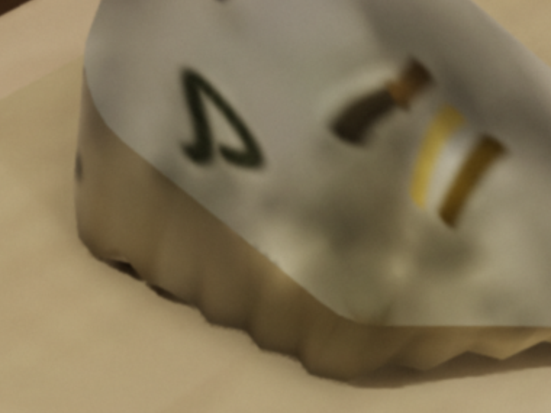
Could you check if the surface at (71, 174) is closer to the camera than 78 cm? -> yes
Guess how far the wrapper at (350, 84) is from the lens. I need it in cm. -> roughly 60.0 cm
At what distance from the camera does the surface at (202, 92) appear? I need it in cm. -> roughly 58.4 cm
How far is the surface at (202, 92) located from the wrapper at (350, 84)? I need it in cm. -> roughly 3.0 cm
Need depth of the surface at (354, 83) from the camera. I need it in cm. -> roughly 60.0 cm
Depth to the surface at (257, 291), please. I need it in cm. -> roughly 58.3 cm
How far is the surface at (477, 393) from me, looking through this camera? I need it in cm. -> roughly 59.7 cm
